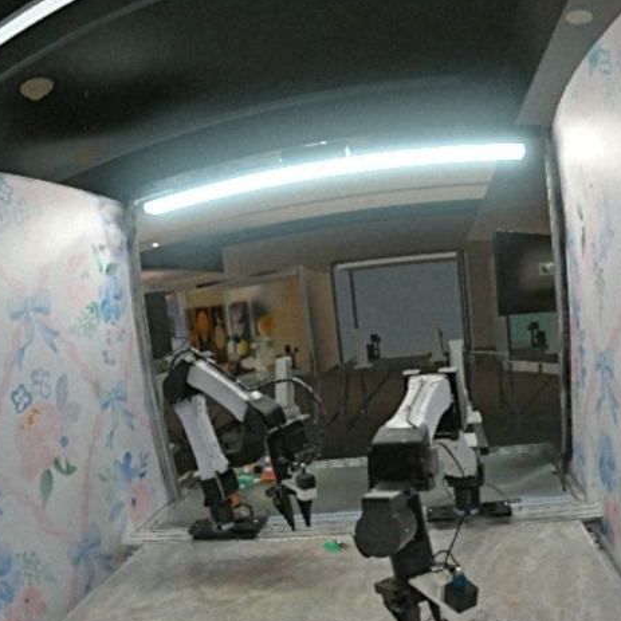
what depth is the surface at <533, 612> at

approx. 62.9 cm

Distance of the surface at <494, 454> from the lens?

approx. 148.3 cm

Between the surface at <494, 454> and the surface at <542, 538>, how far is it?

approx. 62.7 cm

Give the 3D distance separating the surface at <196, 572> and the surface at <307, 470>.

approx. 67.2 cm

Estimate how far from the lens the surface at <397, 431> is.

approx. 63.1 cm

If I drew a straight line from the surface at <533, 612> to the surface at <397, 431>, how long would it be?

approx. 38.9 cm

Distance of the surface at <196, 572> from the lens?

approx. 98.9 cm

